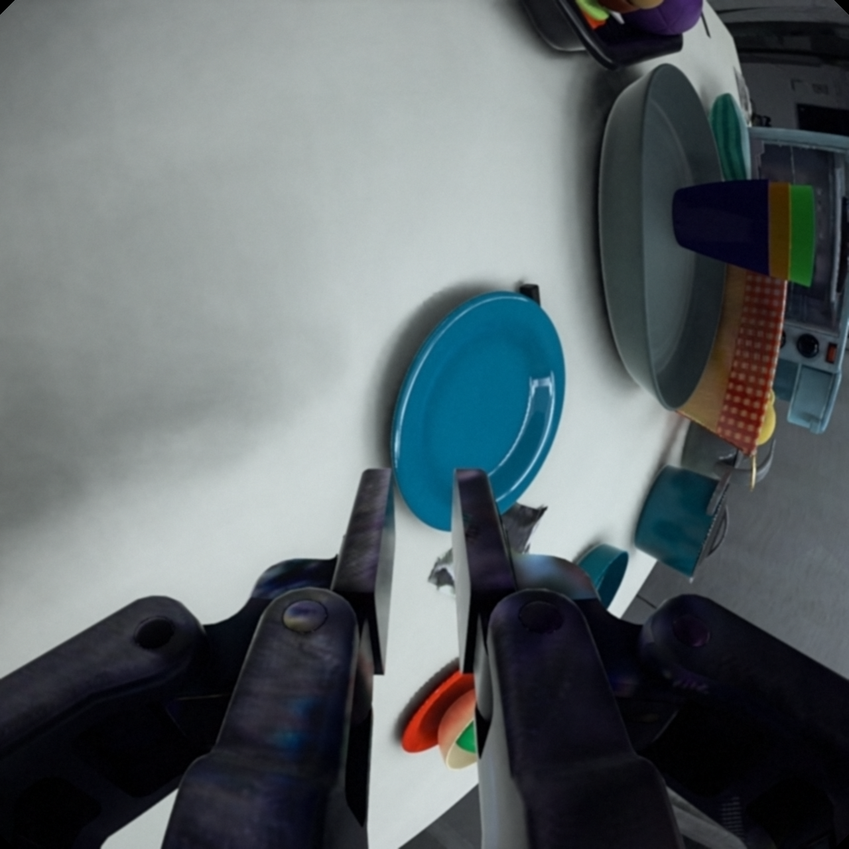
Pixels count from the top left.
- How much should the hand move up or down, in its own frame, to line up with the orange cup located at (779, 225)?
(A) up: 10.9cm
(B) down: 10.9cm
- (A) up: 10.9cm
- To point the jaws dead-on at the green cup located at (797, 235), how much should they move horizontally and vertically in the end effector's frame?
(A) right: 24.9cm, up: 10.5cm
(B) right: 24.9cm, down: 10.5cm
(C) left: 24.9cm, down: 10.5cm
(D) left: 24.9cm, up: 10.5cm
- (A) right: 24.9cm, up: 10.5cm
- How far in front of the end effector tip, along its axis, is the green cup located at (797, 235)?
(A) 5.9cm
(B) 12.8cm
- (B) 12.8cm
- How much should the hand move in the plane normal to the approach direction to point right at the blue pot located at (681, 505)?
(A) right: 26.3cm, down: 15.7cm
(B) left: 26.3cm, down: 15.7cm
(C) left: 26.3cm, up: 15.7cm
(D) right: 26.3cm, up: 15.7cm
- (A) right: 26.3cm, down: 15.7cm
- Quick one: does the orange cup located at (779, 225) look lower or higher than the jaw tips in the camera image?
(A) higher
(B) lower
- (A) higher
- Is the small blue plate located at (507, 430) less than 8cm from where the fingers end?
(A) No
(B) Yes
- (A) No
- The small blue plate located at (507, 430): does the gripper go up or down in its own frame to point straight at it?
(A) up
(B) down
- (B) down
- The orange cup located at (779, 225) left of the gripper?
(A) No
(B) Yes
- (A) No
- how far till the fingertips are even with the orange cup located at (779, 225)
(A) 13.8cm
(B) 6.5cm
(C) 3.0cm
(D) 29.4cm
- (A) 13.8cm
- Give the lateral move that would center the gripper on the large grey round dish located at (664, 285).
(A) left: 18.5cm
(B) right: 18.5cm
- (B) right: 18.5cm
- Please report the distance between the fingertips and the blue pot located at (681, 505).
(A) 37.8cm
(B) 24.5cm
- (A) 37.8cm
